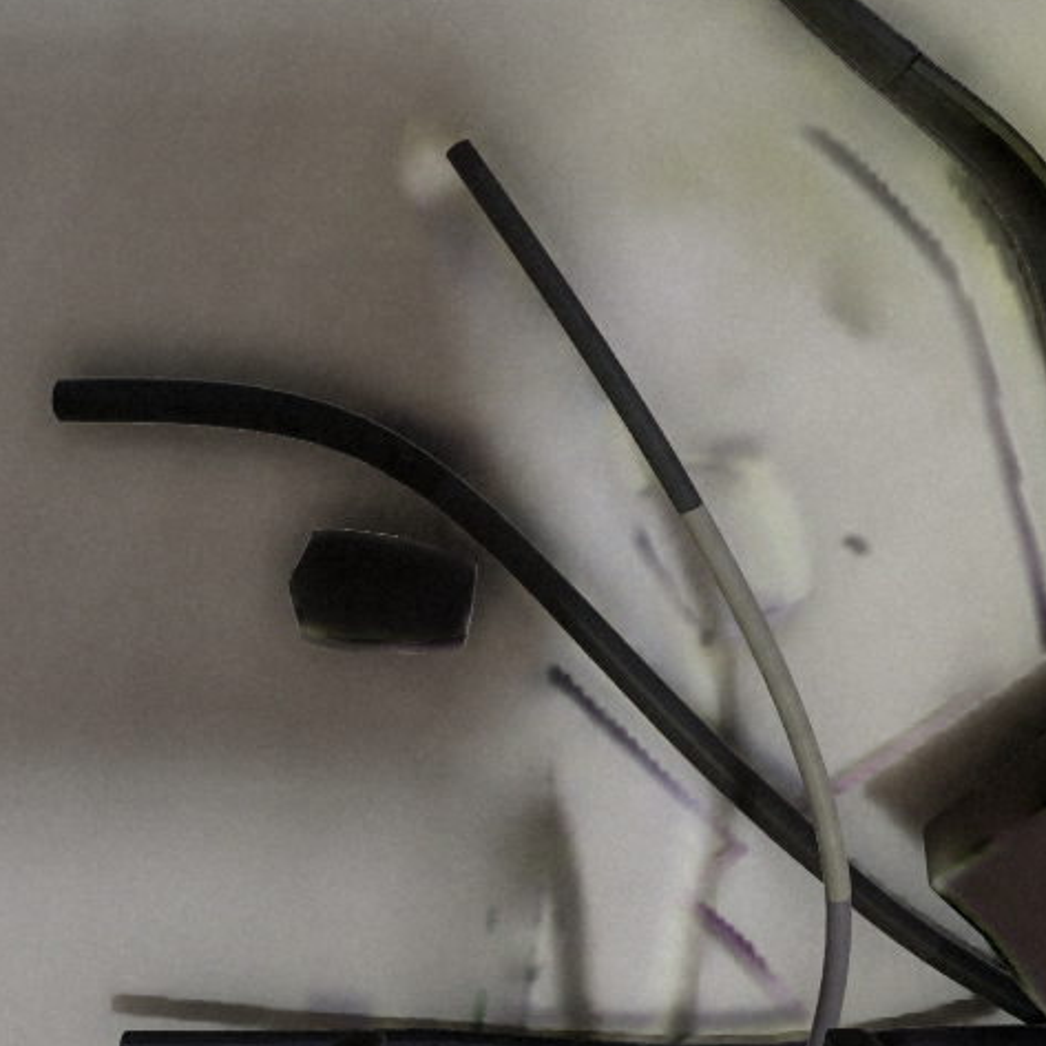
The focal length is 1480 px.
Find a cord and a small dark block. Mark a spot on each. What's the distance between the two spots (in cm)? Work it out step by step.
Cord: at (542, 268), depth ≈ 13.6 cm
Small dark block: at (385, 604), depth ≈ 15.5 cm
Gap in the image plane ≈ 3.7 cm
Depth gap = 15.5 − 13.6 = 1.9 cm
Distance = √(gap in the image plane² + depth gap²) = √(3.7² + 1.9²) = 4.2 cm
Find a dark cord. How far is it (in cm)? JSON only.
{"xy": [1002, 162], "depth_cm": 13.0}
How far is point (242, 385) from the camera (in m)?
0.146
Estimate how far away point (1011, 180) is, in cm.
13.2
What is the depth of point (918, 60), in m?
0.126
